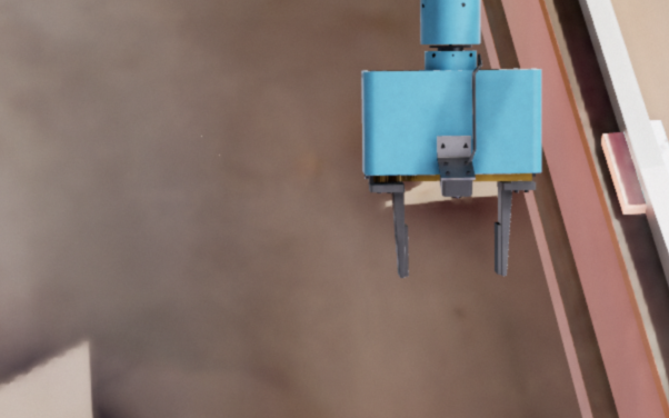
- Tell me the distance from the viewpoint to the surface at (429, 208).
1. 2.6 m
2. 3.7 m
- 1
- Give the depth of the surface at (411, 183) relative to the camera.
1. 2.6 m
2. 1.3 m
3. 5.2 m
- 1
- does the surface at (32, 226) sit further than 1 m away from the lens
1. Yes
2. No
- 1
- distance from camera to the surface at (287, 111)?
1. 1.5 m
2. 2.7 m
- 2
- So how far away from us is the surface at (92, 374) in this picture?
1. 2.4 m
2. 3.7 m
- 1
